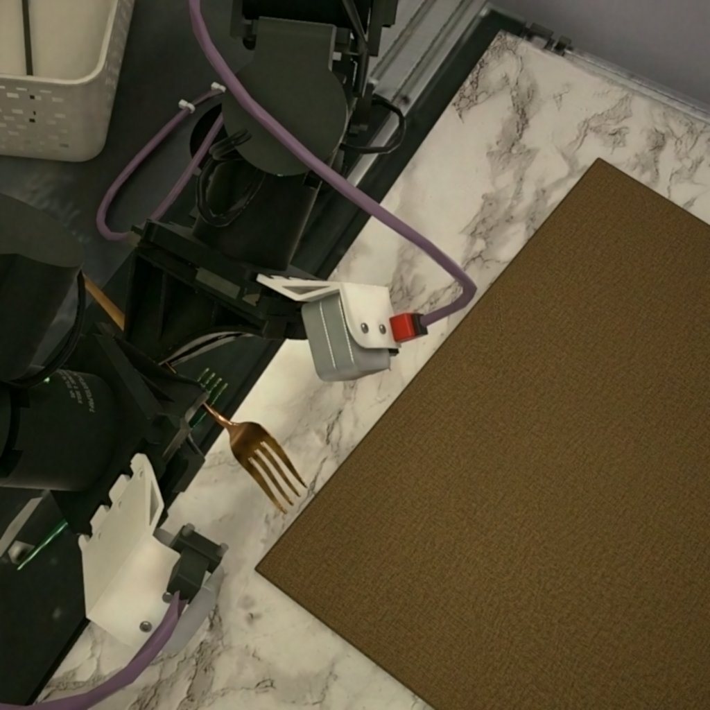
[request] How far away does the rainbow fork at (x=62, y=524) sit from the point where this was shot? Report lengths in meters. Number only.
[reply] 0.780
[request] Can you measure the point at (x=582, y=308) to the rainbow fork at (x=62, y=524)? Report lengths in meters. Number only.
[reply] 0.435
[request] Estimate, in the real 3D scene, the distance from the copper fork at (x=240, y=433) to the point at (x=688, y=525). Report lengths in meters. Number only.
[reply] 0.366
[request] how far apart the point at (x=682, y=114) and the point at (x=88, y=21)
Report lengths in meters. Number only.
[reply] 0.542
